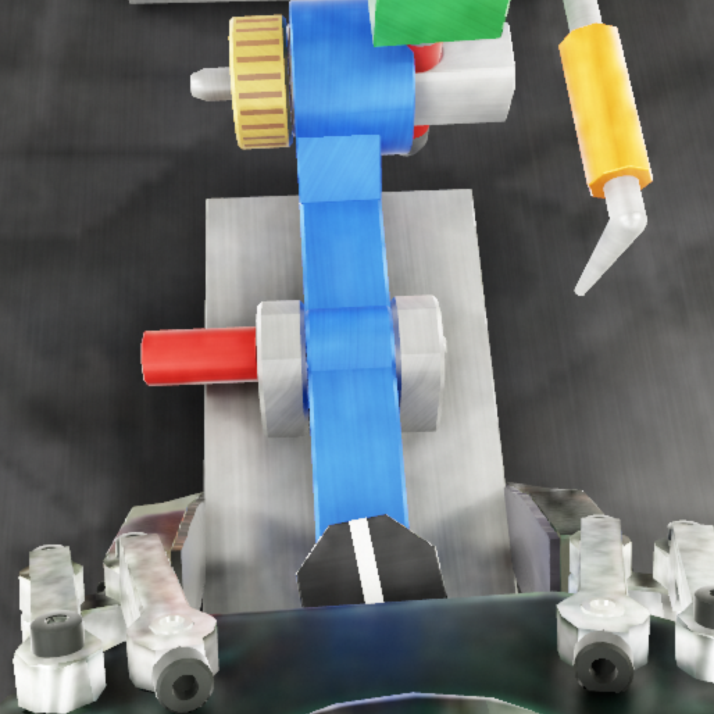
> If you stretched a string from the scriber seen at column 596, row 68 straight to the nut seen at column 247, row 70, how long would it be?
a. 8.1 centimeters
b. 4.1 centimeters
a.
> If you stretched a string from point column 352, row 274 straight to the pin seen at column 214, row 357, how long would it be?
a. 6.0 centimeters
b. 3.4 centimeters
b.
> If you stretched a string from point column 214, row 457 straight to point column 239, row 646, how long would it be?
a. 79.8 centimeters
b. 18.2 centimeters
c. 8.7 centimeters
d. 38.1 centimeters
c.
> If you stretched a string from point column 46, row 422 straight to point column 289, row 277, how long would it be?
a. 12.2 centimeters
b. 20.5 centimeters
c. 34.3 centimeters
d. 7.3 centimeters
d.
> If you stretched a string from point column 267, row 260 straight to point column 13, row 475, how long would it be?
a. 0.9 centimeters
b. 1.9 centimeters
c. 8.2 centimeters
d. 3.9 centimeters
c.
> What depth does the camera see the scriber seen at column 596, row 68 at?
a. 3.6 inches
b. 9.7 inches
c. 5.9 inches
c.
